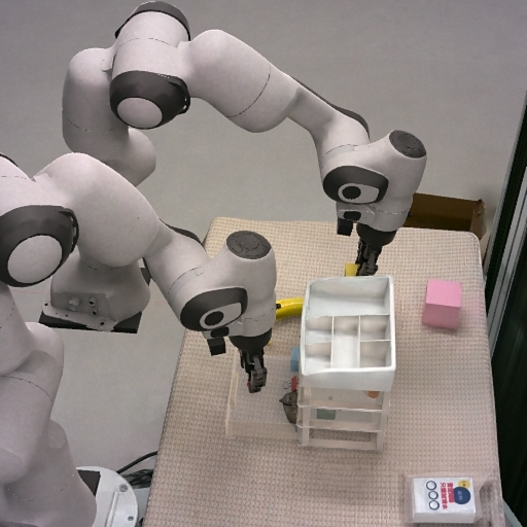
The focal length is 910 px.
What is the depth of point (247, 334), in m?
1.494
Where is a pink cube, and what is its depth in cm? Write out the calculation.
Location: (446, 301)
Edges: (439, 327), (445, 280)
Apparent span = sqrt((445 - 439)**2 + (327 - 280)**2) = 47 px
Actual span ~ 9.6 cm
Distance from the camera = focal length * actual span / apparent span = 910 * 9.6 / 47 = 185.9 cm
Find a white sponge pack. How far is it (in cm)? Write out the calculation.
Location: (463, 498)
Edges: (403, 496), (479, 498)
Apparent span = sqrt((479 - 403)**2 + (498 - 496)**2) = 76 px
Actual span ~ 12.7 cm
Distance from the camera = focal length * actual span / apparent span = 910 * 12.7 / 76 = 152.1 cm
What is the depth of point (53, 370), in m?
1.329
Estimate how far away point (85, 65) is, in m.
1.411
